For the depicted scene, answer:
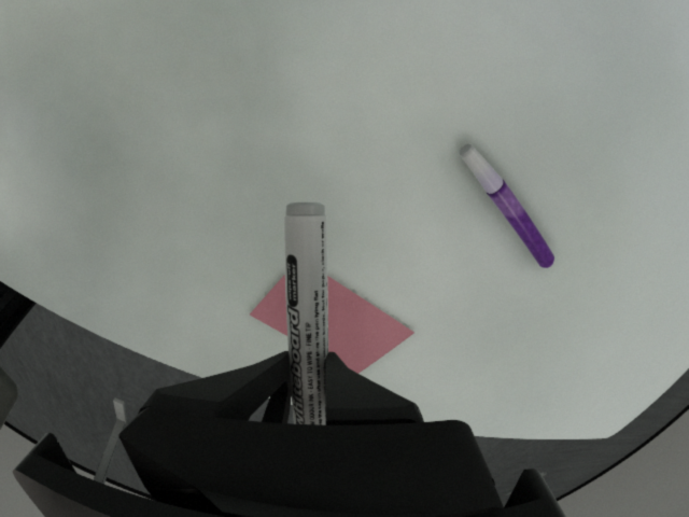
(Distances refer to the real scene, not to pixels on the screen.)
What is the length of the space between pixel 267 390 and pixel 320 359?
0.110ft

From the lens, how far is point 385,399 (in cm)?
6.8

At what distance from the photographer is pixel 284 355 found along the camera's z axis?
0.399 ft

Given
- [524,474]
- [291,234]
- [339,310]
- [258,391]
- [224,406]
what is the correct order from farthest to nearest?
[339,310] → [291,234] → [258,391] → [224,406] → [524,474]

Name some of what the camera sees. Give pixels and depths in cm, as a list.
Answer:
- purple glue pen (515,220): 21.3 cm
- white marker (307,321): 12.2 cm

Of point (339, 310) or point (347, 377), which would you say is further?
point (339, 310)

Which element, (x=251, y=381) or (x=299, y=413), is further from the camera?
(x=299, y=413)

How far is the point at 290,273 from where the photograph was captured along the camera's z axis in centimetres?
12.1

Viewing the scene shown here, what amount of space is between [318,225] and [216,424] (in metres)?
0.079

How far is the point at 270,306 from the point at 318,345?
151mm

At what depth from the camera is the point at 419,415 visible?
62 millimetres

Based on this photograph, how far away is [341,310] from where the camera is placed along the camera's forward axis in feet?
0.887

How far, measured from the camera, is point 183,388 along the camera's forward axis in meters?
0.068

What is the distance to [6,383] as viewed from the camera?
0.795ft

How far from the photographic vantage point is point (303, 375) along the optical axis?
125mm

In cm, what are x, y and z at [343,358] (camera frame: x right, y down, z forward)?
(-0.1, 9.3, 30.3)

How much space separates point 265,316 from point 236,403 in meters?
0.208

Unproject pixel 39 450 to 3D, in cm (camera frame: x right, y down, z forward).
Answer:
(-6.0, 3.8, 3.8)
